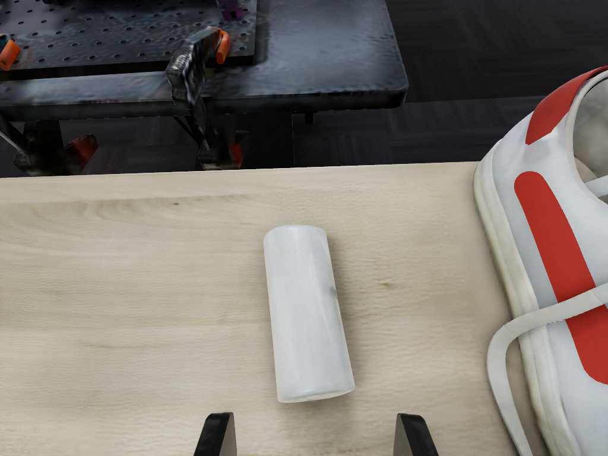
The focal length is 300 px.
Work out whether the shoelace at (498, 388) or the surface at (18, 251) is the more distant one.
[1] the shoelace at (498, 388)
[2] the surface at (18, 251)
2
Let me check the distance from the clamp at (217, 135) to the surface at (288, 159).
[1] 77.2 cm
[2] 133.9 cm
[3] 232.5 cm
1
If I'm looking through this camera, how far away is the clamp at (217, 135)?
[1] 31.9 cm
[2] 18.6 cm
1
